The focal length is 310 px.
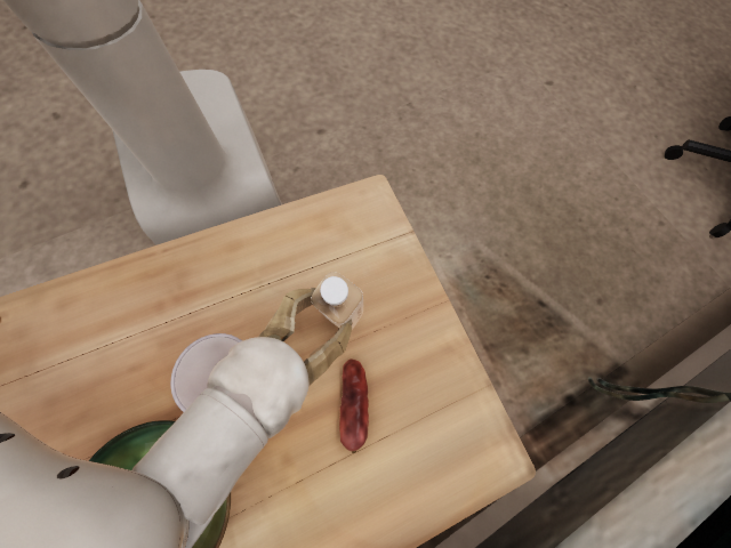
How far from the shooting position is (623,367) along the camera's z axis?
1.00 metres

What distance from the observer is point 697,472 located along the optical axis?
1.774ft

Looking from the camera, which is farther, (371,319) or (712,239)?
(712,239)

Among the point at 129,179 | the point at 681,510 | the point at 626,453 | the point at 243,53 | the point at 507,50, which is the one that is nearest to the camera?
the point at 681,510

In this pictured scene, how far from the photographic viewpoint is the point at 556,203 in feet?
3.91

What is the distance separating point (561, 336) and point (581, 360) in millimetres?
94

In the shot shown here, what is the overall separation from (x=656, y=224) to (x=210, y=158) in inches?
61.78

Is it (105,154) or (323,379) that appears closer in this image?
(323,379)

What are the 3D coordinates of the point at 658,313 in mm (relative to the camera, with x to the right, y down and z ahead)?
(1027, 138, 1070)

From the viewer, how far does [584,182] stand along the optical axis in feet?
4.05

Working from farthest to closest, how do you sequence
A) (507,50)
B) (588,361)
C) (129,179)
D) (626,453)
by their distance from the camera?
(507,50)
(588,361)
(129,179)
(626,453)

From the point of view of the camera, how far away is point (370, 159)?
120.5cm

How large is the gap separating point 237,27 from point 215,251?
1396 millimetres

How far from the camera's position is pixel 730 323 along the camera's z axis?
1071 mm

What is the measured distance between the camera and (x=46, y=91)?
1.21 meters

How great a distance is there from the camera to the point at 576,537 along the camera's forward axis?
49.3 centimetres

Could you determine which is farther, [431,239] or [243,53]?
[243,53]

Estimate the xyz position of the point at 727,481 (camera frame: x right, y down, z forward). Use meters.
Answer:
(0.644, 0.369, 0.544)

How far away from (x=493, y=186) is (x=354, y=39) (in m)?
0.95

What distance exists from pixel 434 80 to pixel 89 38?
1.29m

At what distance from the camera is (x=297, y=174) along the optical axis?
1.16 meters

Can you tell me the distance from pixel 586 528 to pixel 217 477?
1.962 ft

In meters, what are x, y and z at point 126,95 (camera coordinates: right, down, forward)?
(-0.393, -0.293, 0.501)
